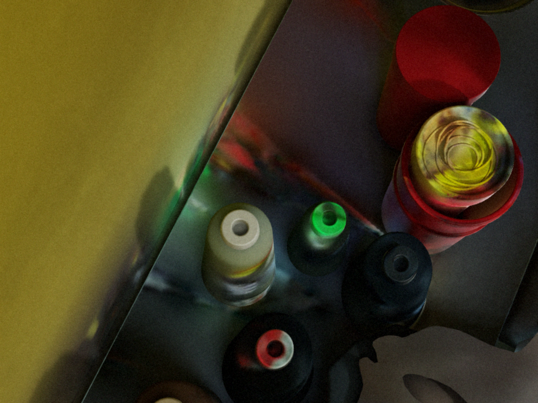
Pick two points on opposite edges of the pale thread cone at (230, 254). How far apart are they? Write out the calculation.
Physical span ≈ 4.3 cm
Endpoints: (203, 254), (274, 254)
Span in the image = 274 − 203 = 71 px
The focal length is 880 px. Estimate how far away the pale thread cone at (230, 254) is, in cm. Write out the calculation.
Depth = focal length × physical span ÷ span in the image = 880 × 4.3 ÷ 71 = 53.3 cm
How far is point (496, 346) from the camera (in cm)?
61.2
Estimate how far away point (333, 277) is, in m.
0.620
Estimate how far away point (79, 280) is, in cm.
46.2
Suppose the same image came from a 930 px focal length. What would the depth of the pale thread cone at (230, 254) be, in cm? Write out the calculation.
Depth = focal length × physical span ÷ span in the image = 930 × 4.3 ÷ 71 = 56.3 cm
